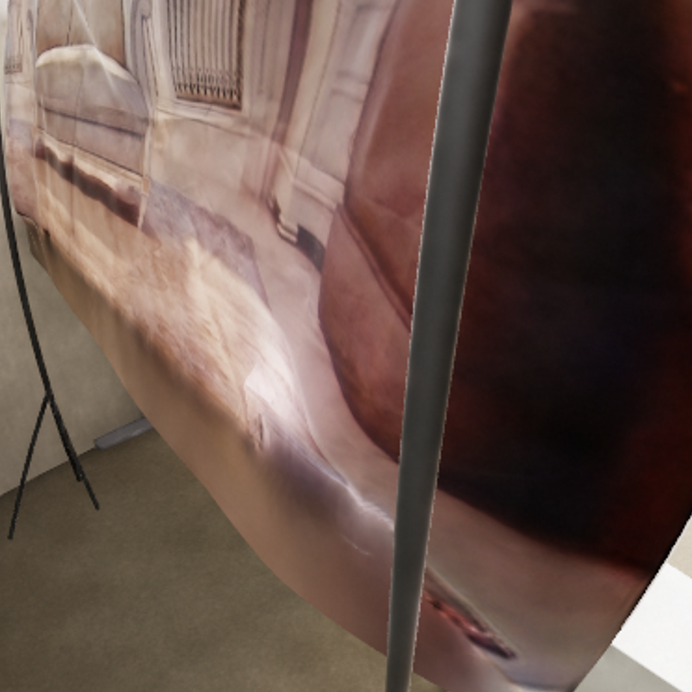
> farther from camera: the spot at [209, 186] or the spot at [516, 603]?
The spot at [209, 186]
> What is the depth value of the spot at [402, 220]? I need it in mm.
About 330 millimetres
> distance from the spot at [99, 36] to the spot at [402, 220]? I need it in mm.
About 663 millimetres
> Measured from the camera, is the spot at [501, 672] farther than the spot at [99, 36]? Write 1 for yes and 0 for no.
0
